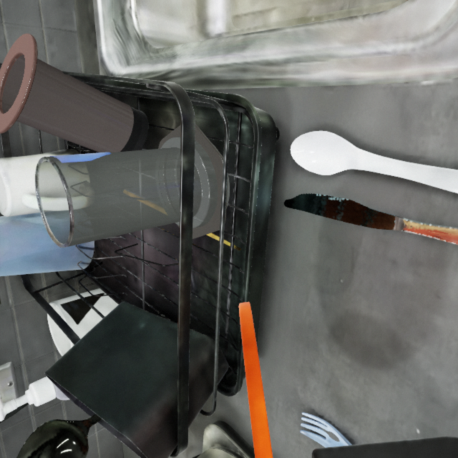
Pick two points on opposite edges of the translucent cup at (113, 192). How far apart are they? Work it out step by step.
Physical size ≈ 6.1 cm
Edges: (107, 152), (121, 234)
Size in pixels = √((121 − 107)² + (234 − 152)²) = 83 px
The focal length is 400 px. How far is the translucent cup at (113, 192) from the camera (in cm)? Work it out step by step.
Depth = focal length × physical size ÷ size in pixels = 400 × 6.1 ÷ 83 = 29.4 cm
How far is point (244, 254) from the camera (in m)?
0.38
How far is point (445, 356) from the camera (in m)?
0.28
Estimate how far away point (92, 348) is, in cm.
38.8
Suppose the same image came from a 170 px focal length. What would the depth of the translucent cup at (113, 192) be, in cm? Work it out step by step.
Depth = focal length × physical size ÷ size in pixels = 170 × 6.1 ÷ 83 = 12.5 cm
